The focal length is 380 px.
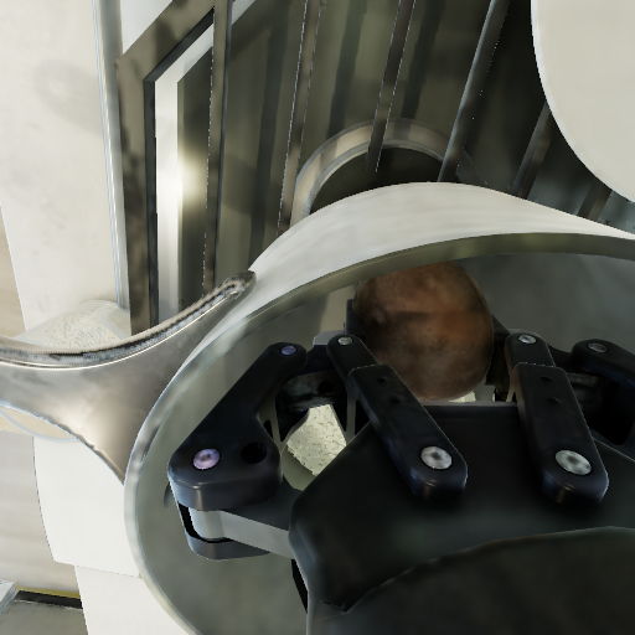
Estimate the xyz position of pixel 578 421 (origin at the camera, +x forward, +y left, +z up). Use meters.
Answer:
(0.083, -0.058, -0.023)

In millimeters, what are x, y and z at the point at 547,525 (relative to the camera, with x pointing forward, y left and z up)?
(68, -41, -37)

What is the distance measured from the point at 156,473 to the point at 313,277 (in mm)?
87

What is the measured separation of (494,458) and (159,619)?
520 millimetres

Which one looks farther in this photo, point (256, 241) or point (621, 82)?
point (256, 241)

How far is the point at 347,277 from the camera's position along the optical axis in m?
0.072

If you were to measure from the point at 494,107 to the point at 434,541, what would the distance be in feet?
0.680

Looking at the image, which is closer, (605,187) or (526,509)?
(526,509)

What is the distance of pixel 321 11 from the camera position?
0.180m

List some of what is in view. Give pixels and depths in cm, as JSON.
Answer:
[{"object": "hob grate", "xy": [137, 149], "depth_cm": 16.9}]

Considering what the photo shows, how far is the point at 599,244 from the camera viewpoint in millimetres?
67

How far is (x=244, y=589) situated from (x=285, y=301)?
0.488ft

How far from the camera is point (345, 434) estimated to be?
11.9 centimetres

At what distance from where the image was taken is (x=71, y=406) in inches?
4.01

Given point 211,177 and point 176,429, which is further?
point 211,177

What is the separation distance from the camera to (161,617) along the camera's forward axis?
42.9cm

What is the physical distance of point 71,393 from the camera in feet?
0.328

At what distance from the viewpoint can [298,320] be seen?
19.8 cm
